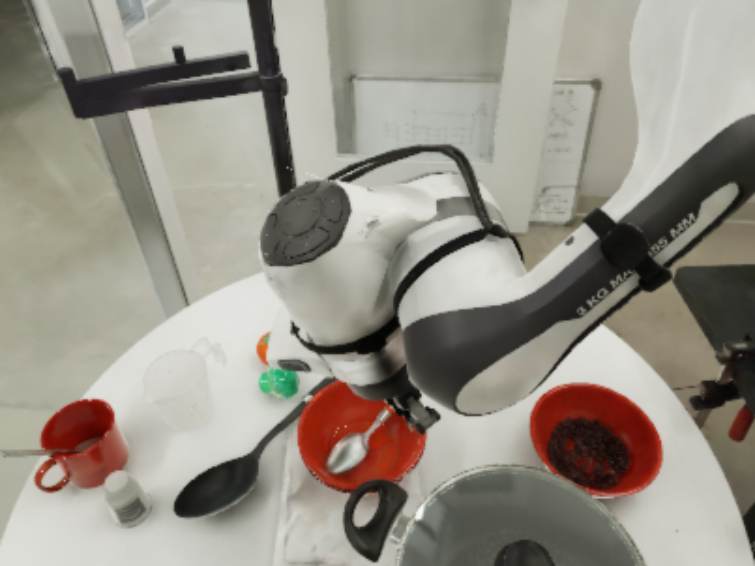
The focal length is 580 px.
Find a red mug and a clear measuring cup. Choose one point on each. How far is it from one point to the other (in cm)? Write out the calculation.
Red mug: at (62, 424), depth ≈ 75.2 cm
Clear measuring cup: at (171, 385), depth ≈ 83.6 cm
Difference in the image plane ≈ 11.3 cm
Depth difference = 83.6 - 75.2 = 8.4 cm
Distance = √(difference in the image plane² + depth difference²) = √(11.3² + 8.4²) = 14.1 cm
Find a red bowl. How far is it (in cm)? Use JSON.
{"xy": [651, 454], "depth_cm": 73.1}
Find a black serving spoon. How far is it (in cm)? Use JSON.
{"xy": [220, 484], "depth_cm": 74.3}
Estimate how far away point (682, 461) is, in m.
0.768
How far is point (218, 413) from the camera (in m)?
0.831
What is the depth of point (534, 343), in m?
0.341
